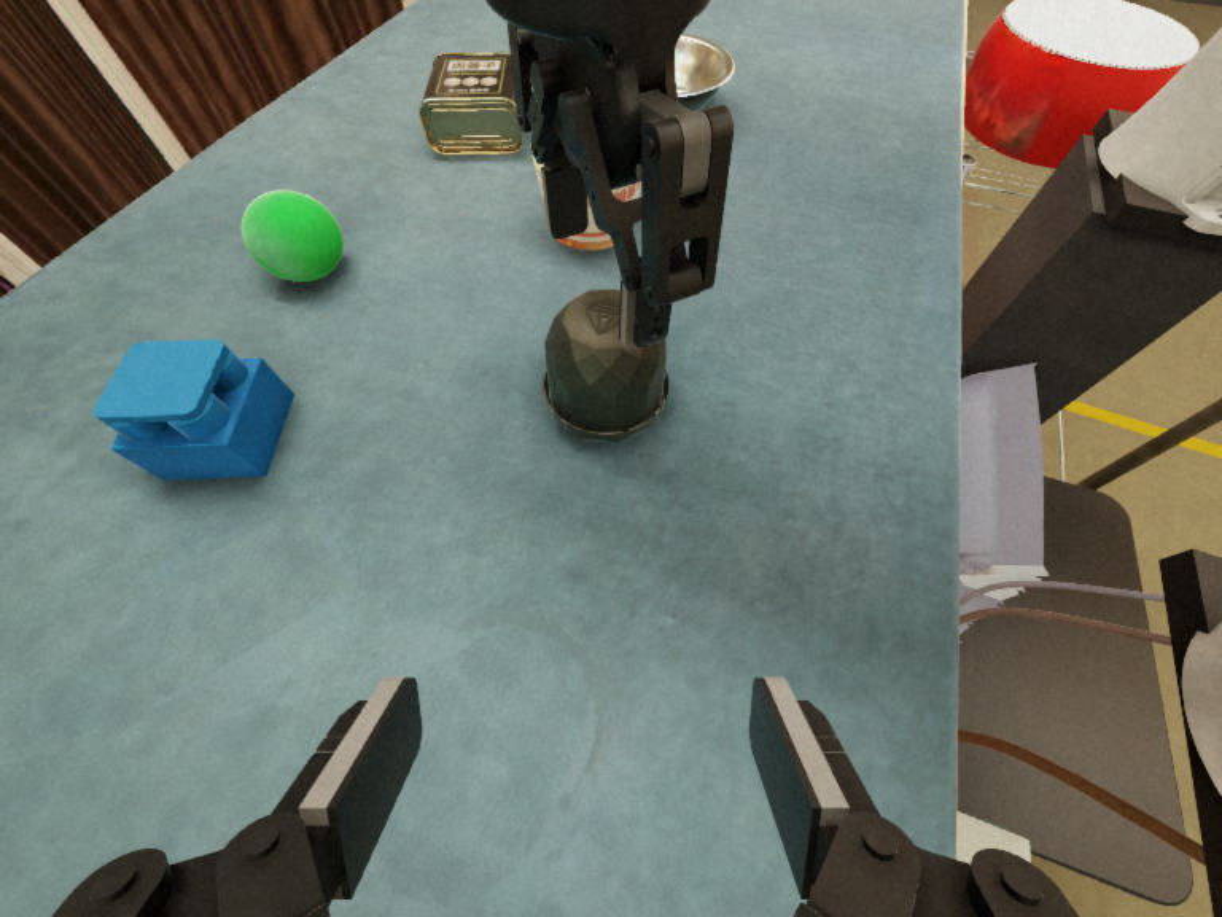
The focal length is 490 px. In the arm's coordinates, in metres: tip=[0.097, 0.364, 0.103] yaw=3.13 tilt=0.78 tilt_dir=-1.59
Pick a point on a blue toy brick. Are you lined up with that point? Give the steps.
Blue toy brick: pixel (210, 409)
Spot straight below the gripper: (596, 714)
Error right in the picture: about -0.210 m
Error up in the picture: about 0.145 m
Picture right, in the arm's axes = (cos(yaw), sin(yaw)) = (cos(3.13), sin(3.13)) = (-1.000, 0.012)
Picture up, in the arm's axes = (-sin(yaw), cos(yaw)) = (-0.012, -1.000)
Move = error right * picture right + error up * picture up = -0.210 * (-1.000, 0.012) + 0.145 * (-0.012, -1.000) = (0.208, -0.148) m
Target = tip + move = (0.097, 0.364) + (0.208, -0.148) = (0.305, 0.216) m
Distance to move = sqrt(0.208^2 + (-0.148)^2) = 0.255 m
Lined up (within 0.02 m)? 0.255 >= 0.02, so no
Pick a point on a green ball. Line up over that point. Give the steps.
Green ball: pixel (279, 233)
Spot straight below the gripper: (596, 714)
Error right in the picture: about -0.224 m
Error up in the picture: about 0.297 m
Picture right, in the arm's axes = (cos(yaw), sin(yaw)) = (cos(3.13), sin(3.13)) = (-1.000, 0.012)
Picture up, in the arm's axes = (-sin(yaw), cos(yaw)) = (-0.012, -1.000)
Move = error right * picture right + error up * picture up = -0.224 * (-1.000, 0.012) + 0.297 * (-0.012, -1.000) = (0.220, -0.300) m
Target = tip + move = (0.097, 0.364) + (0.220, -0.300) = (0.317, 0.064) m
Distance to move = sqrt(0.220^2 + (-0.300)^2) = 0.372 m
Lined up before moving (within 0.02 m)? 0.372 >= 0.02, so no
